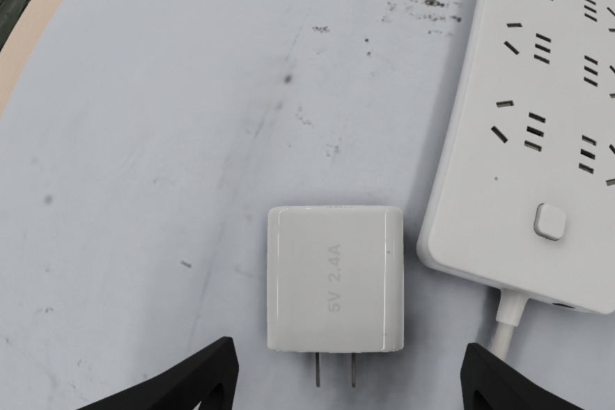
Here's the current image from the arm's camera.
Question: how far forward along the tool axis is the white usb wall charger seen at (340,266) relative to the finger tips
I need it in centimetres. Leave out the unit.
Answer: 2.3

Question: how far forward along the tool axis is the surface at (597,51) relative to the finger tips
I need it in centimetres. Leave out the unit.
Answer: 7.4

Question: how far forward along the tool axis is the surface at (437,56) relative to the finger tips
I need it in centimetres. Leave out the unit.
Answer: 9.8

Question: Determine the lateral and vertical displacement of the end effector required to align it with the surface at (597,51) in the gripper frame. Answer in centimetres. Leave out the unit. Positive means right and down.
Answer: (11.4, -10.3)

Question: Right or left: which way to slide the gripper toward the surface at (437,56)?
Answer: right

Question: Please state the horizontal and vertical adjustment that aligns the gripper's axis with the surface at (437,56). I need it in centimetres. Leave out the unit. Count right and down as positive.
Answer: (3.9, -9.0)

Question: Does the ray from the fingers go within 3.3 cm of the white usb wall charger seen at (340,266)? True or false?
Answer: true

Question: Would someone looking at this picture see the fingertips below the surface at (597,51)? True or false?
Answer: true

